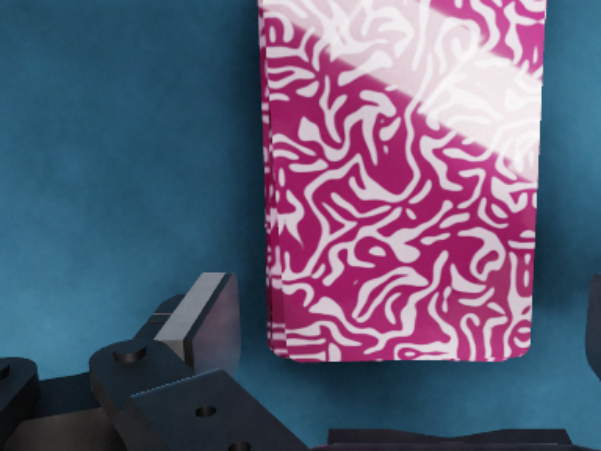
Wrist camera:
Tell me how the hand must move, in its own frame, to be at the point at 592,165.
right: 4 cm, up: 3 cm and forward: 1 cm
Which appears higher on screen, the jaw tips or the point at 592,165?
the point at 592,165
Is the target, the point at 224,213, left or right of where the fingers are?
left
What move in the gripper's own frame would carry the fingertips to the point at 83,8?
left: 7 cm, up: 7 cm and forward: 1 cm
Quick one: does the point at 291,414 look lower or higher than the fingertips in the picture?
lower
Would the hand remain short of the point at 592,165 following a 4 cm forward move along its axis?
no
